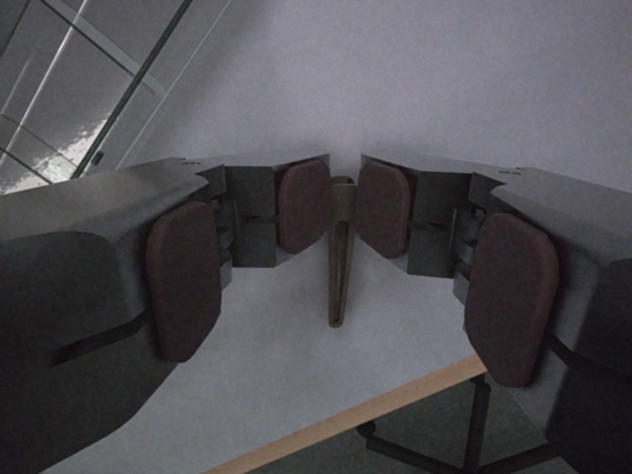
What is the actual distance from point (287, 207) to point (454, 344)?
15.0 centimetres

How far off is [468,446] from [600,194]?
114.8 centimetres

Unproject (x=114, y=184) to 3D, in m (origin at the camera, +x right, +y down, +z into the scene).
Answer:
(-0.041, -0.011, 0.069)

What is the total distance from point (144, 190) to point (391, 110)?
12.3cm

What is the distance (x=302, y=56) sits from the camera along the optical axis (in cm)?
14.8

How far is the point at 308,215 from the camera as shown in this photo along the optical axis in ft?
0.390

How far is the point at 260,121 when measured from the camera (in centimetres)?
15.8

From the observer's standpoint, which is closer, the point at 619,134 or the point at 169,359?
the point at 169,359

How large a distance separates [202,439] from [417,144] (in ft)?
0.740

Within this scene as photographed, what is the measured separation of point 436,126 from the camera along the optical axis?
159 mm

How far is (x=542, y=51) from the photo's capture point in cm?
14.8

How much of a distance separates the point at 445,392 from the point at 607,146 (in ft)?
3.421

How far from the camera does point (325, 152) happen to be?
0.427 feet

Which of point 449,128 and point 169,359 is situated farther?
point 449,128

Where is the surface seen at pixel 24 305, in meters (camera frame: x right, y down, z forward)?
(-0.037, 0.009, 0.044)

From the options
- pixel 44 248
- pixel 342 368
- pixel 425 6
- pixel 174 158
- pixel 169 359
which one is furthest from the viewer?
pixel 342 368

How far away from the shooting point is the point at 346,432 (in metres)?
1.090

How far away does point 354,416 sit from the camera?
0.260 metres

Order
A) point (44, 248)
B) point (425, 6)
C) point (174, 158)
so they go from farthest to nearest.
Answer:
1. point (425, 6)
2. point (174, 158)
3. point (44, 248)

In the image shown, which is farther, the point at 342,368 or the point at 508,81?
the point at 342,368

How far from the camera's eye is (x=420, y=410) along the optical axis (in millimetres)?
1060

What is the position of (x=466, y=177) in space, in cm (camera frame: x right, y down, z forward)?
(4.2, -1.7, 9.5)

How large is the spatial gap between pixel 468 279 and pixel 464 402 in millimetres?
1152
